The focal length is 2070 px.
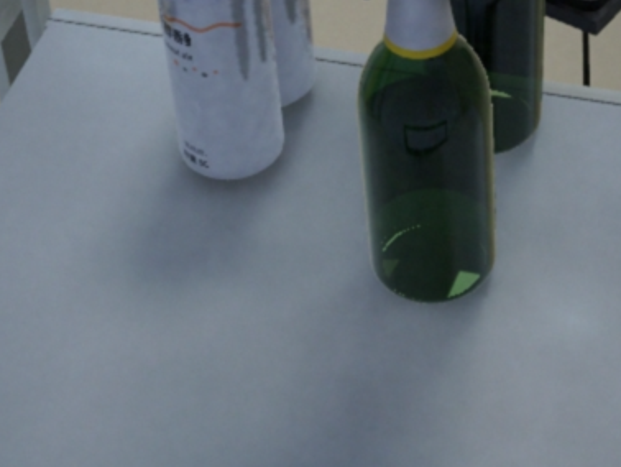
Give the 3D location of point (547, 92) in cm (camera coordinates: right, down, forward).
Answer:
(15.5, -9.1, 134.3)

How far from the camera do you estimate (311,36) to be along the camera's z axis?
4.356 ft

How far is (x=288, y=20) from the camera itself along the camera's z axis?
1.294m

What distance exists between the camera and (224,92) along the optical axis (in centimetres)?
124.3

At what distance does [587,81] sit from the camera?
5.191ft

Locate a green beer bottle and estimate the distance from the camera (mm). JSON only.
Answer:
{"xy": [413, 122], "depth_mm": 1112}

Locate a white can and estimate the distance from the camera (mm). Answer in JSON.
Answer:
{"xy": [212, 5], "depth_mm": 1196}

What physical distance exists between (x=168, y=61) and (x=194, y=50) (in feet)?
0.115

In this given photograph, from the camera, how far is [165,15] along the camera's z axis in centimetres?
122.0

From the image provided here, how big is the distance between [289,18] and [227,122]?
0.276 feet

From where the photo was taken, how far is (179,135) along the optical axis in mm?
1294

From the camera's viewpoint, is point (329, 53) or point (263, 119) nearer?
point (263, 119)

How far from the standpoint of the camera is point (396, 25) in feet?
3.582

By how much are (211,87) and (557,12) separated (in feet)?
0.898

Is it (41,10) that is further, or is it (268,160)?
(41,10)

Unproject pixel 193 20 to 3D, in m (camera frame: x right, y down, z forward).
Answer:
(-0.068, -0.124, 1.205)

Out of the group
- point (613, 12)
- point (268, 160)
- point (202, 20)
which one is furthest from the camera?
point (613, 12)

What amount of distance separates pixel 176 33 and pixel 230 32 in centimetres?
3.3

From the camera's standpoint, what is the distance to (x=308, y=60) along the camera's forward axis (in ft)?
4.368
